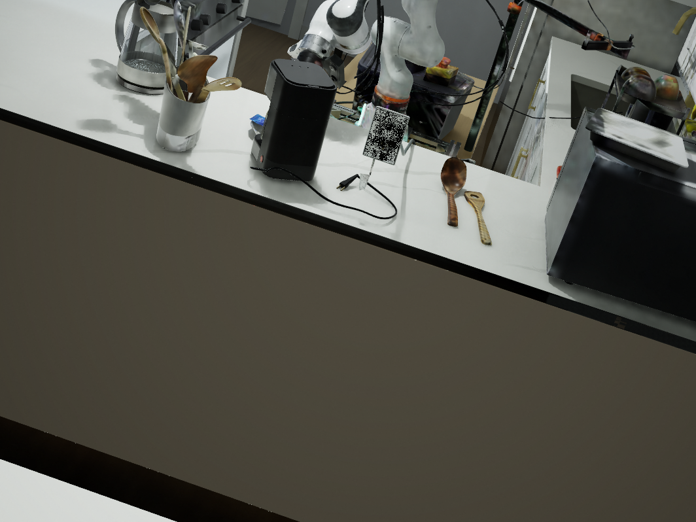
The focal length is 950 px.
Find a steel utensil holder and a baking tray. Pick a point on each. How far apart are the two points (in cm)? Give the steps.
Steel utensil holder: pixel (175, 119), depth ≈ 227.0 cm
Baking tray: pixel (647, 144), depth ≈ 217.8 cm
Difference in the image plane ≈ 110.8 cm
Depth difference = 227.0 - 217.8 = 9.2 cm
Distance = √(difference in the image plane² + depth difference²) = √(110.8² + 9.2²) = 111.2 cm
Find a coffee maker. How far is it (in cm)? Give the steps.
Pixel: (290, 96)
Opposite edges: (268, 111), (327, 126)
Apparent size = √((327 - 268)² + (126 - 111)²) = 61 px
Real size ≈ 14.8 cm
Depth = focal length · real size / apparent size = 950 · 14.8 / 61 = 230.5 cm
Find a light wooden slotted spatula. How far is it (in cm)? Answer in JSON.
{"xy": [479, 203], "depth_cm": 252.1}
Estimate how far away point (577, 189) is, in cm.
219.0
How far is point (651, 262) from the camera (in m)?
2.18
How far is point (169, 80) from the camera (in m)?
2.31
